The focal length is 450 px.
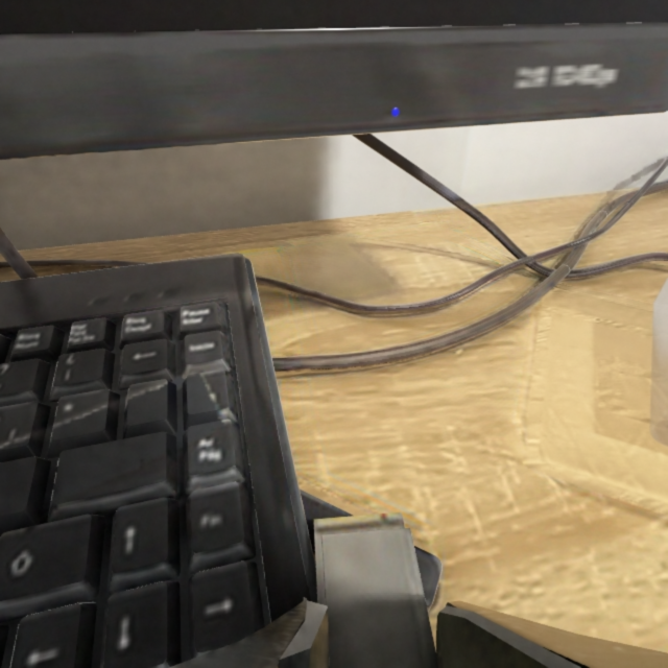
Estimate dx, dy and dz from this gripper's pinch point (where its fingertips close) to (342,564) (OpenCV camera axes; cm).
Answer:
(-0.7, 0.1, 1.4)

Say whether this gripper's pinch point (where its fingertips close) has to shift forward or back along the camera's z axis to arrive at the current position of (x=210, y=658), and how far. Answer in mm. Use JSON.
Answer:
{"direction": "back", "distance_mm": 41}

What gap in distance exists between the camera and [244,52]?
0.252 ft

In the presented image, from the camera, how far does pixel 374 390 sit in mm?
175

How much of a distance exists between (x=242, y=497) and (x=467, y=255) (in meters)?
0.185

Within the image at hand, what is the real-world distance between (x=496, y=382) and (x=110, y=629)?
14.6 centimetres

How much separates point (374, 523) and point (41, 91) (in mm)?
105

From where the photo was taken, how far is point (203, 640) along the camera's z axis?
0.089m

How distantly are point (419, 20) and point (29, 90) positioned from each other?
0.067m

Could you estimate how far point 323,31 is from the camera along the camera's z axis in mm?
78

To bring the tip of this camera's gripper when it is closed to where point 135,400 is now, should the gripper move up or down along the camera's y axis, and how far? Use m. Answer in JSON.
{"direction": "up", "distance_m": 0.030}

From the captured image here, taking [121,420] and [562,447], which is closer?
[121,420]

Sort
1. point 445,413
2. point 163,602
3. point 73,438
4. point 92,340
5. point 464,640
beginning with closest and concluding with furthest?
point 464,640 < point 163,602 < point 73,438 < point 92,340 < point 445,413

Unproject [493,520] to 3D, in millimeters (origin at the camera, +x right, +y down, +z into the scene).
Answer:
(49, 57, 138)

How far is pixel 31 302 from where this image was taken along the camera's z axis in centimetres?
15.7

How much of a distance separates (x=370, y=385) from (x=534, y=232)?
159 millimetres

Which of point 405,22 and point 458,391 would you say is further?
point 458,391

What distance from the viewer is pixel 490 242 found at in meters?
0.256

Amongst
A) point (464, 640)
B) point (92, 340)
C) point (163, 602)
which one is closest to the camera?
point (464, 640)

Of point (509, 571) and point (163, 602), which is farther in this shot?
point (509, 571)

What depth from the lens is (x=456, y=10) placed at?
8.3cm

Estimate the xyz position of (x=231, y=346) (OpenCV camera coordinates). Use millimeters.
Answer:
(-34, 4, 149)

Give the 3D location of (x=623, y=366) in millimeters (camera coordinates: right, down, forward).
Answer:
(120, 14, 186)

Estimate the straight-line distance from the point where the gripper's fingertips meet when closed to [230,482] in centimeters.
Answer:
4.6

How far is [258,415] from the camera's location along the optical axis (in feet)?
0.420

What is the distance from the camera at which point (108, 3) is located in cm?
7.0

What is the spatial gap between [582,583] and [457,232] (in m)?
0.190
